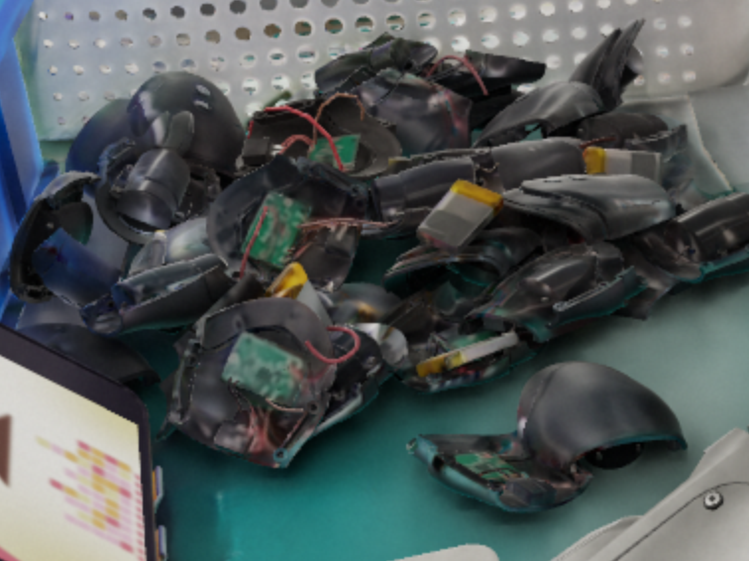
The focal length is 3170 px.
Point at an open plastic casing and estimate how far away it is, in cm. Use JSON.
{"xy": [222, 389], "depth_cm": 110.6}
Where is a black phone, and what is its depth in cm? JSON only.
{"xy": [56, 482], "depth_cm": 101.3}
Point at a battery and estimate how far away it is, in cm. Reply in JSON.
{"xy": [464, 226], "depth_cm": 115.5}
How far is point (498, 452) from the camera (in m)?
1.090
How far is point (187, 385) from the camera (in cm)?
110.1
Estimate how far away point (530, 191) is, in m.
1.173
